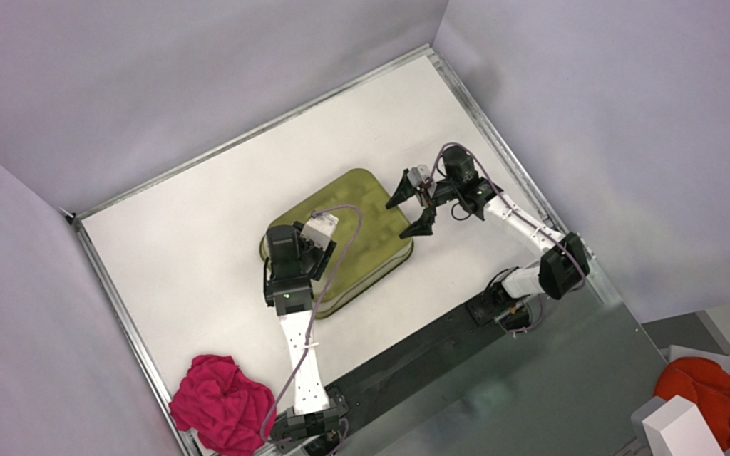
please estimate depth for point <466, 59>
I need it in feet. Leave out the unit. 5.8
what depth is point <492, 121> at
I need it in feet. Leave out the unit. 5.9
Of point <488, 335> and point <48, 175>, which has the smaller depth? point <48, 175>
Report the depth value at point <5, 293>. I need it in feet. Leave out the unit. 2.9
